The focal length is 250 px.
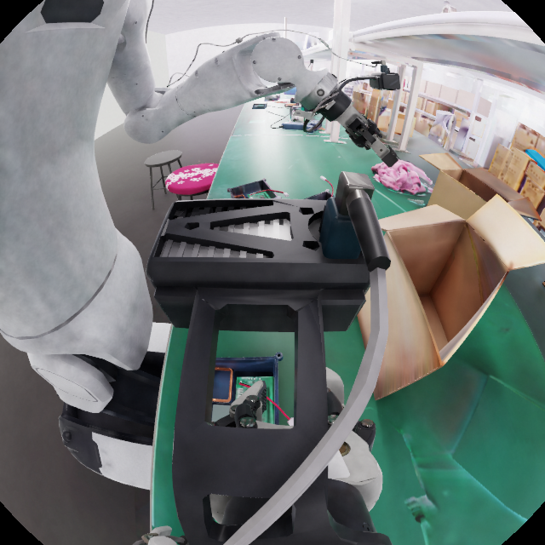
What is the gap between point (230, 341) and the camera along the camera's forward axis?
0.303 m

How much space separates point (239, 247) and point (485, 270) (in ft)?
1.017

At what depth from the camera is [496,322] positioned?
12.10 inches

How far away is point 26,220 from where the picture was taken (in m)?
0.116

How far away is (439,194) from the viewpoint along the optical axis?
42.4 centimetres

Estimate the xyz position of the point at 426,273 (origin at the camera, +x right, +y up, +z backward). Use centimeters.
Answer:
(23.0, -0.2, -31.8)

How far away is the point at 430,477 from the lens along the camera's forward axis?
16.9 centimetres

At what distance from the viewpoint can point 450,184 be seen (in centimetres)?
39.0

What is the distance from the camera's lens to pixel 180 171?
4.588ft

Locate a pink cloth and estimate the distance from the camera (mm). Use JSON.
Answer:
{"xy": [395, 175], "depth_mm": 591}

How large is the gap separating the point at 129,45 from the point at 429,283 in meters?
0.622

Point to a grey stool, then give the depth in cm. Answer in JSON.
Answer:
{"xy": [157, 163], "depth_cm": 166.5}

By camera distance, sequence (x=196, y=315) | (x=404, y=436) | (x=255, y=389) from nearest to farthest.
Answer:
(x=196, y=315) → (x=255, y=389) → (x=404, y=436)

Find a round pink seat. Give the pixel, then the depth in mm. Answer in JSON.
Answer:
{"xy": [187, 180], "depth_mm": 1309}

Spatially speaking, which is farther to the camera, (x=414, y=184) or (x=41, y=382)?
(x=41, y=382)

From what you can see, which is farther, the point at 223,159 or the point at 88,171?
the point at 223,159

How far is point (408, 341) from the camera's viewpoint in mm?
195

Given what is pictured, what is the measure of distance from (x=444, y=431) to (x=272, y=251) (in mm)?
326

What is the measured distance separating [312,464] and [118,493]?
126.8 cm

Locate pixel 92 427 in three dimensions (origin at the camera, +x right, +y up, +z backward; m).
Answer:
(-0.587, -0.504, -0.533)
